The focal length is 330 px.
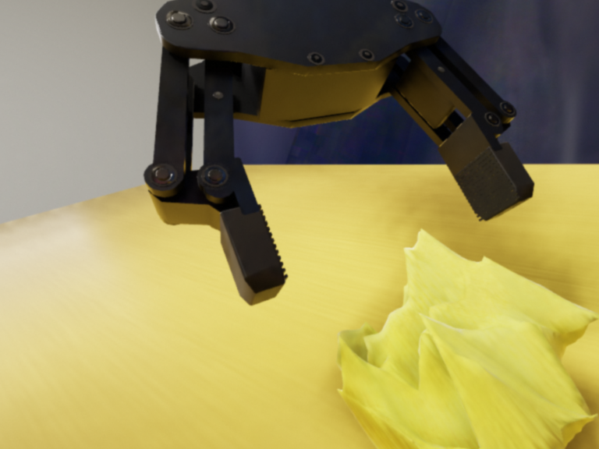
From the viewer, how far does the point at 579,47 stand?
20.31 inches

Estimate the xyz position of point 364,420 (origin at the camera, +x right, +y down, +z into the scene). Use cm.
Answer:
(1.5, 4.3, 7.1)

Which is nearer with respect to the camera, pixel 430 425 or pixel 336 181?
pixel 430 425

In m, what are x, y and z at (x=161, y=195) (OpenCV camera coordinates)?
(-0.029, -0.006, 0.072)

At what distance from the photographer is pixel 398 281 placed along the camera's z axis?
0.532ft

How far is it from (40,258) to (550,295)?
0.348m

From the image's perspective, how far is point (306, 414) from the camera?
0.333 ft

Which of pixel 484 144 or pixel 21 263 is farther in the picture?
pixel 21 263

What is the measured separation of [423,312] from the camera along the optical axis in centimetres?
8.1

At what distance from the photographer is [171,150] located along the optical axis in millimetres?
74

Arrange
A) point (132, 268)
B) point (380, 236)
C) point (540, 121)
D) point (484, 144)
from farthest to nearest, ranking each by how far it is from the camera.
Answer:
point (540, 121), point (132, 268), point (380, 236), point (484, 144)

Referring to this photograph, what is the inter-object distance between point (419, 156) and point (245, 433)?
83.7 centimetres

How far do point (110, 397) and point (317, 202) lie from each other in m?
0.225

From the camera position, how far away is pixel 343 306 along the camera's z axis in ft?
0.493

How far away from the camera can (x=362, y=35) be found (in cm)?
9.8

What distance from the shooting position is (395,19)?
105mm

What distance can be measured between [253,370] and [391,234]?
13.1cm
